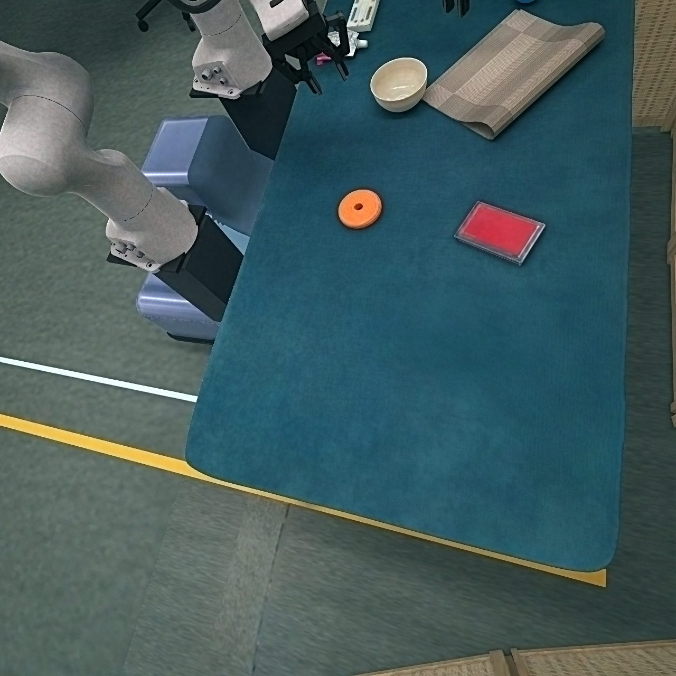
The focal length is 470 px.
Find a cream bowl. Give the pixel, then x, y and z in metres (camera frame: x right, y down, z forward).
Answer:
(393, 91), at (0.122, -0.540, 1.025)

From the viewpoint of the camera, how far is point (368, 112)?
1037 mm

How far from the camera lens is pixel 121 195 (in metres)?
0.863

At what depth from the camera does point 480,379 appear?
755mm

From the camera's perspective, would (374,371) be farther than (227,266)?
No

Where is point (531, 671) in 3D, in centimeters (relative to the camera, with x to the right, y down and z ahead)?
(41.9, 72.1, 101.1)

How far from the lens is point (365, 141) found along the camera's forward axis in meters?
1.008

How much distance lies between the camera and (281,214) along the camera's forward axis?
999 millimetres

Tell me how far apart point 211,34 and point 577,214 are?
883 millimetres

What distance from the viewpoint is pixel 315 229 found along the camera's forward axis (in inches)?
37.75

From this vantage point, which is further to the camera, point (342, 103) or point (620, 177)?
point (342, 103)

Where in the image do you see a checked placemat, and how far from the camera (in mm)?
[525, 66], 947 mm

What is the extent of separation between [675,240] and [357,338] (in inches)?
45.65

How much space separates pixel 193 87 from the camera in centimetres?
122.6

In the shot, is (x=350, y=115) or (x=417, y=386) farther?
(x=350, y=115)

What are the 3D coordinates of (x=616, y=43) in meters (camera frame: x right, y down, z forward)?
(0.549, -0.580, 0.920)

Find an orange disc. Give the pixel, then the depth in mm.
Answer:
(348,212), 933 mm

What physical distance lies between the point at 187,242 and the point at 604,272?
32.04 inches

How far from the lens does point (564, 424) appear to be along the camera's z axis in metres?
0.696

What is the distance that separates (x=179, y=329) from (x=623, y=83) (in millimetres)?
1350
